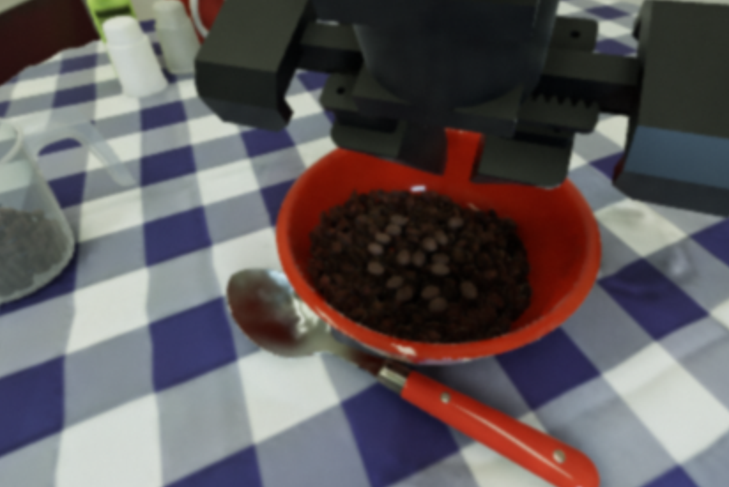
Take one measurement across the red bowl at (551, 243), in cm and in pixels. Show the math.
True size ≈ 15.4 cm
Edge pixels: (285, 275), (596, 220)
Size in pixels = sqrt((596 - 285)^2 + (275 - 220)^2) = 316 px
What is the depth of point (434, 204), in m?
0.290
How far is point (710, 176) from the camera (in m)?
0.115
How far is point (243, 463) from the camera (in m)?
0.194
